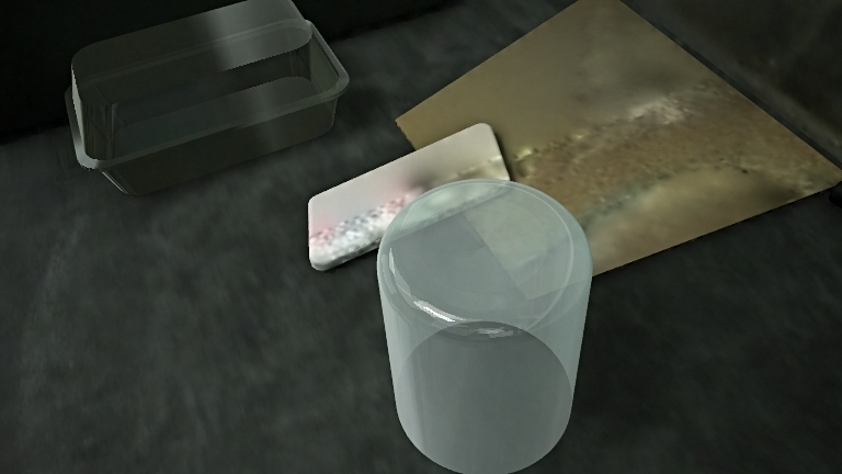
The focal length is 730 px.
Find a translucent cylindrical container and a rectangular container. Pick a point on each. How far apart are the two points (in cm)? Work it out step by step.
Translucent cylindrical container: pixel (493, 376), depth ≈ 21.7 cm
Rectangular container: pixel (158, 79), depth ≈ 35.1 cm
Gap in the image plane ≈ 18.8 cm
Depth gap = 35.1 - 21.7 = 13.4 cm
Straight-line distance = √(gap in the image plane² + depth gap²) = √(18.8² + 13.4²) = 23.1 cm
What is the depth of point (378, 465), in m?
0.271
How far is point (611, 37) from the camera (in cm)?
44.4
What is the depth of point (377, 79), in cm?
43.4
